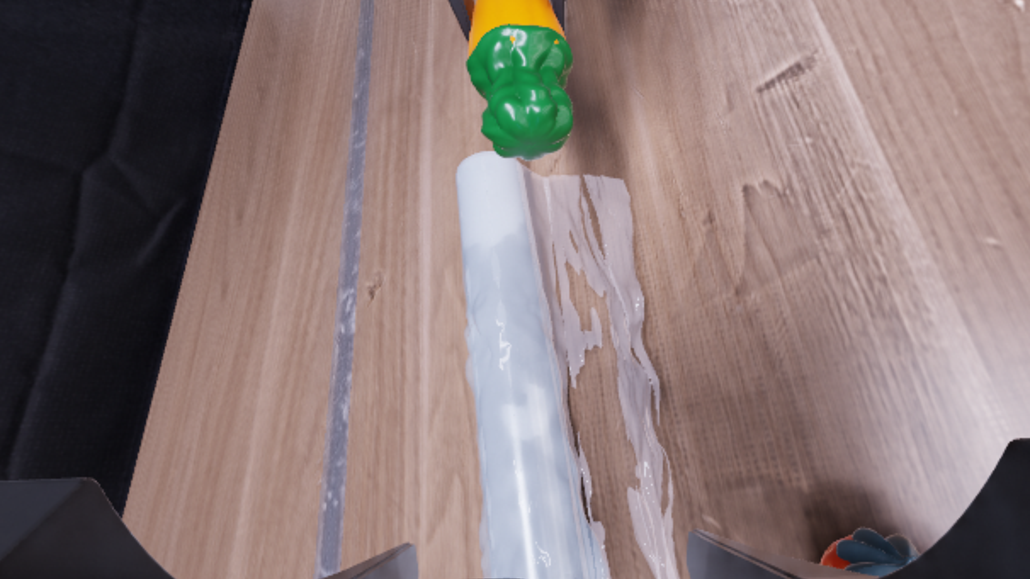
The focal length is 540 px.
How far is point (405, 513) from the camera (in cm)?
31.3
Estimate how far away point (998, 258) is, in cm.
21.3
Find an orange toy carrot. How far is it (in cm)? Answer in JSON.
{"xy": [503, 33], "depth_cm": 19.0}
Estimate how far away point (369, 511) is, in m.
0.327
